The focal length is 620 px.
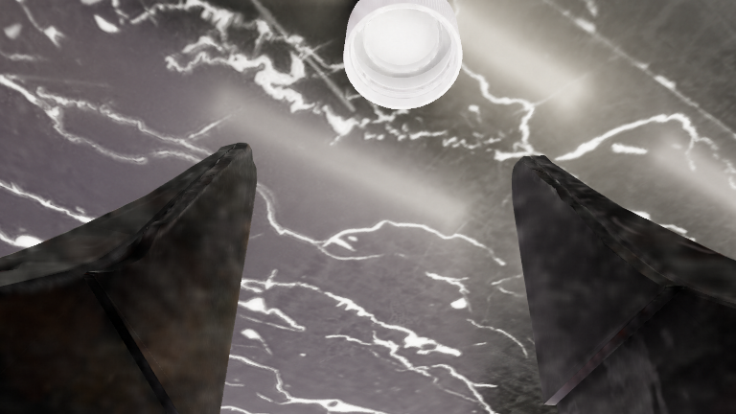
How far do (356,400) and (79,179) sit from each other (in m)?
0.17

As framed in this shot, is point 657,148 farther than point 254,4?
Yes

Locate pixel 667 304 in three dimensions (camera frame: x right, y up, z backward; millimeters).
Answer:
(36, -12, -75)

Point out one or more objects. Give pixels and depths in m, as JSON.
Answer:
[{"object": "white bottle cap", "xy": [394, 49], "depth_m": 0.173}]

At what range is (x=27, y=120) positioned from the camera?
0.20 m

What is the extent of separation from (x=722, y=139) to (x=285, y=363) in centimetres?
19.8

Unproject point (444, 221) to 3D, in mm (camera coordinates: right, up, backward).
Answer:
(27, -5, -220)

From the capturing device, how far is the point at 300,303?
25.4cm

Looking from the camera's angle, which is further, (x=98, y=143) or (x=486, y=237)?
(x=486, y=237)

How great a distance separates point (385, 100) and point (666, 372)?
0.11 m

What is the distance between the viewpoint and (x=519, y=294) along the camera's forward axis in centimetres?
24.6

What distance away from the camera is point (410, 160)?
20.2 centimetres

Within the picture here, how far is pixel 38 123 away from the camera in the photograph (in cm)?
19.6

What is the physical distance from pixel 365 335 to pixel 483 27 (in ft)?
0.48

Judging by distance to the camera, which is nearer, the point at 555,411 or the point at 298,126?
the point at 298,126

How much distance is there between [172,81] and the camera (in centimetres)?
18.4

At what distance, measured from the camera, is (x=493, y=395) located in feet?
0.98

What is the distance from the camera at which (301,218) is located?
0.22 meters
